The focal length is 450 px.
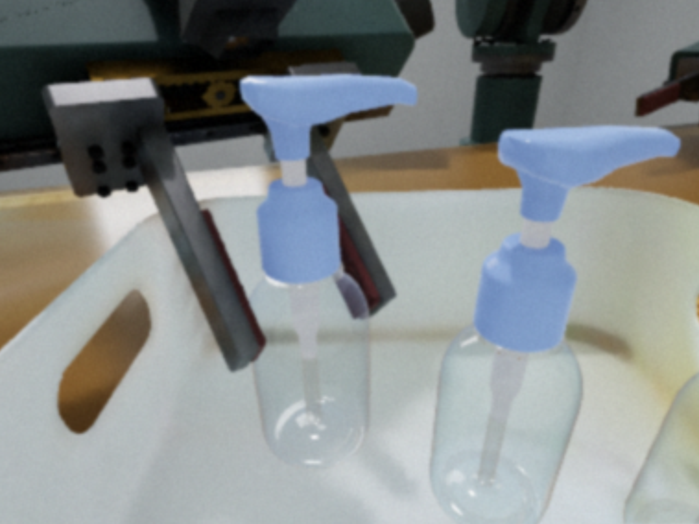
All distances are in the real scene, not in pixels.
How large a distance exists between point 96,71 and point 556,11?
0.735 m

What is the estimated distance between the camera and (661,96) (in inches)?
16.71

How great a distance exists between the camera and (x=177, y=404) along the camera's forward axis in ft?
0.552

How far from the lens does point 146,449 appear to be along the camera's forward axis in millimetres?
144

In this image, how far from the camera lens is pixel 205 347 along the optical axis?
0.646 feet

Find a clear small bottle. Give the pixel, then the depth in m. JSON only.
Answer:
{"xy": [321, 340], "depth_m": 0.110}

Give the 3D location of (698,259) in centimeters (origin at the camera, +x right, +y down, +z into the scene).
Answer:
(12.3, 0.0, 16.1)

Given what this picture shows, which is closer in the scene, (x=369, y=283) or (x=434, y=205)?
(x=369, y=283)

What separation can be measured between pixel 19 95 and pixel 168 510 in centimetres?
12.1

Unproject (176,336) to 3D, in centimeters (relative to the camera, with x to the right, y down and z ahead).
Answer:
(-6.9, 3.0, 17.6)

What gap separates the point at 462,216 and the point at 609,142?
0.339ft

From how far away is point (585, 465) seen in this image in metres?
0.143

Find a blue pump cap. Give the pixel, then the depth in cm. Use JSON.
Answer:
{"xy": [524, 288], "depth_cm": 9.3}

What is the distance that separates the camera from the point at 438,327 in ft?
0.679

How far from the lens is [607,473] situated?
140mm

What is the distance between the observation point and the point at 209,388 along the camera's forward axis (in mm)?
179

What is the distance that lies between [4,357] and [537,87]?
78.4 centimetres

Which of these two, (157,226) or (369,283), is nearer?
(369,283)

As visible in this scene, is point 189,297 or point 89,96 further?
point 189,297
